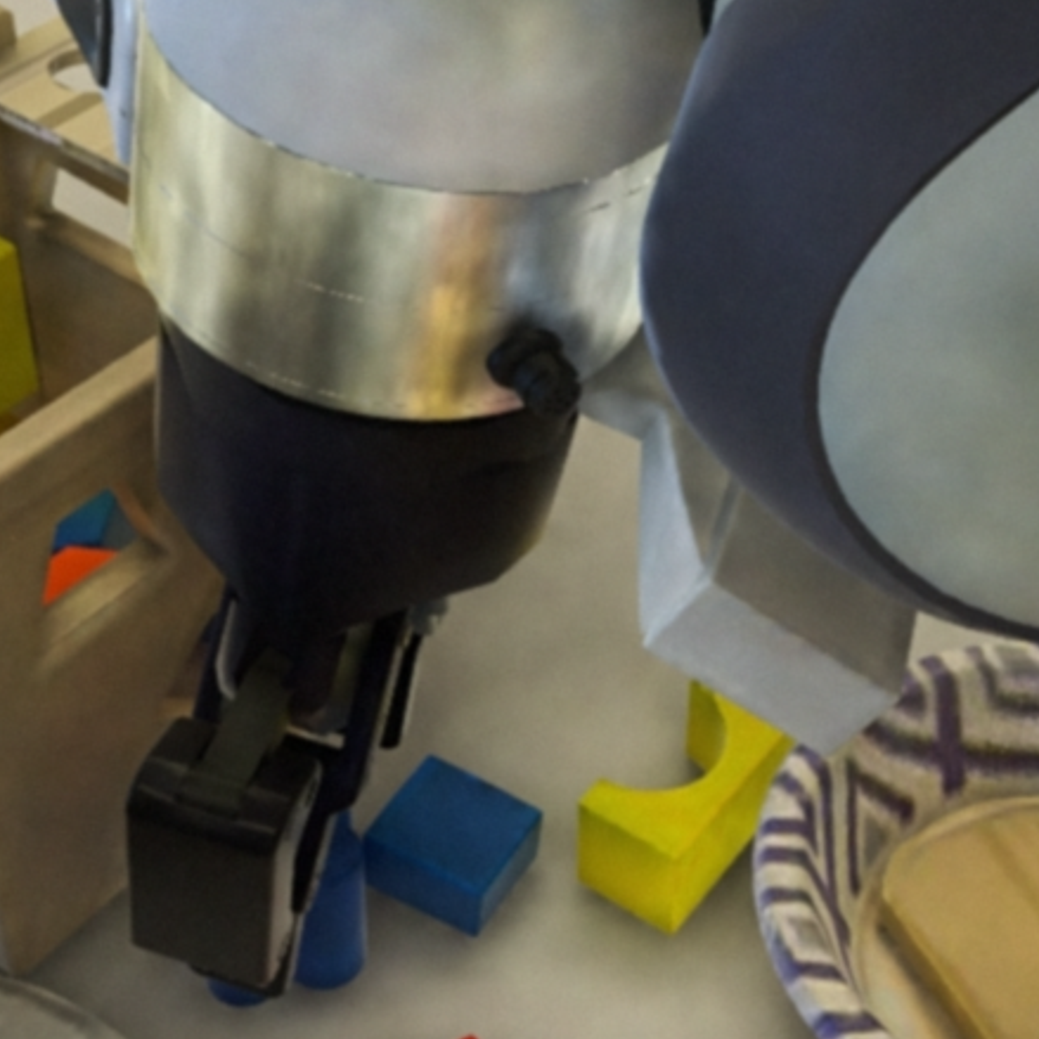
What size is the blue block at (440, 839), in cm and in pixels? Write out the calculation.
Physical size ~ 3.8 cm
Endpoints: (381, 810), (520, 880)
Size in pixels = sqrt((520 - 381)**2 + (880 - 810)**2) = 156 px
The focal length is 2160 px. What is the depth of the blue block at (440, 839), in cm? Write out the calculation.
Depth = focal length * physical size / size in pixels = 2160 * 3.8 / 156 = 52.6 cm
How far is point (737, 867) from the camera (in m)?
0.535
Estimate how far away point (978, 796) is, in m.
0.552
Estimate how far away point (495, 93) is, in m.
0.300
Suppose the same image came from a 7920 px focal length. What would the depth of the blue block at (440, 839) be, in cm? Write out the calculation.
Depth = focal length * physical size / size in pixels = 7920 * 3.8 / 156 = 192.9 cm
